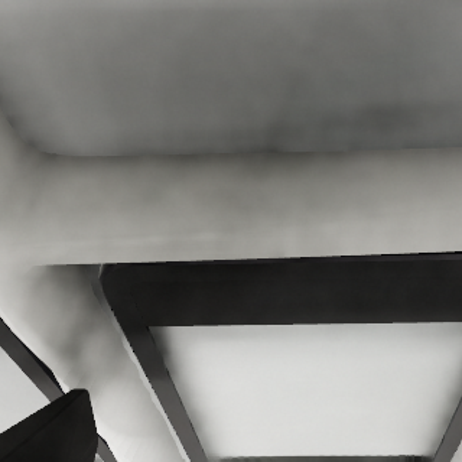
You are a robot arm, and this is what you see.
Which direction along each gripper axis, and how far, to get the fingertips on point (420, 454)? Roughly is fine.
0.04 metres to the right, then 0.06 metres down, then 0.05 metres forward
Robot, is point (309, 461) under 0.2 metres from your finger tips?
yes
